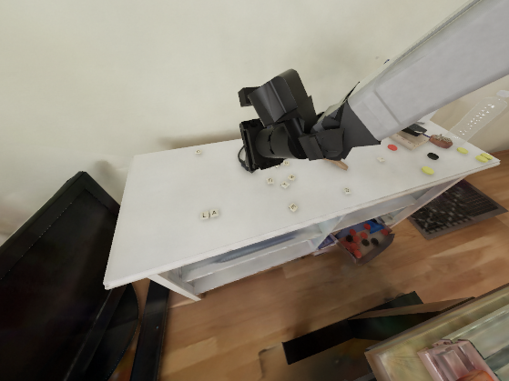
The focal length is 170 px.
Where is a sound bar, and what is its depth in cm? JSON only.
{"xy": [147, 375], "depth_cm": 61.5}
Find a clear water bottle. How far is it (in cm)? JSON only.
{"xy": [483, 115], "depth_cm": 57.0}
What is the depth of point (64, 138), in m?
0.540
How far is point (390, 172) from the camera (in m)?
0.549
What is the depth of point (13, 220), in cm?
71.1
